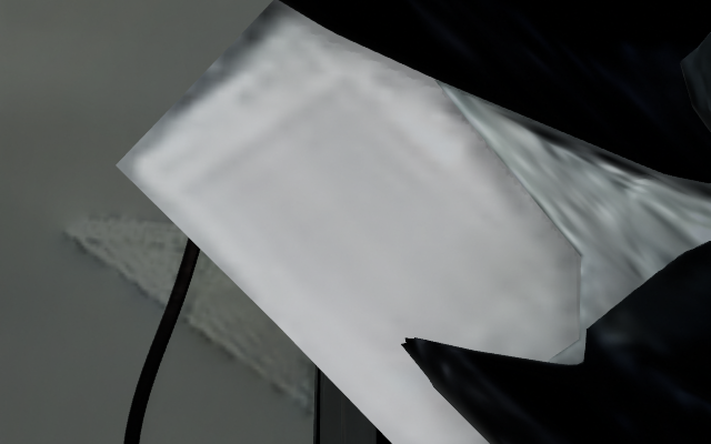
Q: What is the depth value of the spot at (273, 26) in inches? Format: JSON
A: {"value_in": 10.2}
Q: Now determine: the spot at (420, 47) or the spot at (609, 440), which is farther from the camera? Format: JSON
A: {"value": "spot at (420, 47)"}
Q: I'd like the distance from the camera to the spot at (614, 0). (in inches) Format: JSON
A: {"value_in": 9.5}
